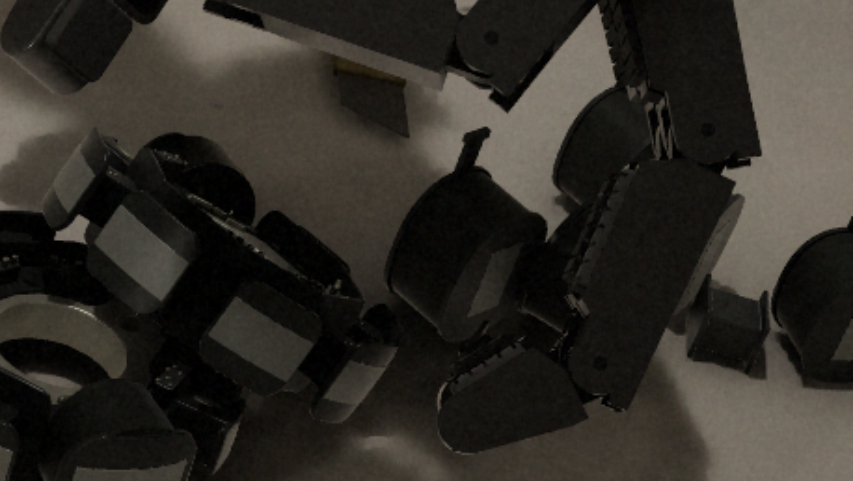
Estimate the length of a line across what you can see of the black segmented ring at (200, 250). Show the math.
Physical size: about 8.2 cm
Edges: (80, 143), (364, 396)
Size in the image = sqrt((364 - 80)^2 + (396 - 143)^2) = 380 px
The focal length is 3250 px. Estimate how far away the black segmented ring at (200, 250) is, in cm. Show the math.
Depth = focal length * physical size / size in the image = 3250 * 8.2 / 380 = 70.1 cm
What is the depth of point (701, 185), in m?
0.65
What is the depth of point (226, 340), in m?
0.68
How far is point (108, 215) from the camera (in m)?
0.70
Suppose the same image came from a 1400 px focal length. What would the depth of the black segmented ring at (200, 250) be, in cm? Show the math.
Depth = focal length * physical size / size in the image = 1400 * 8.2 / 380 = 30.2 cm
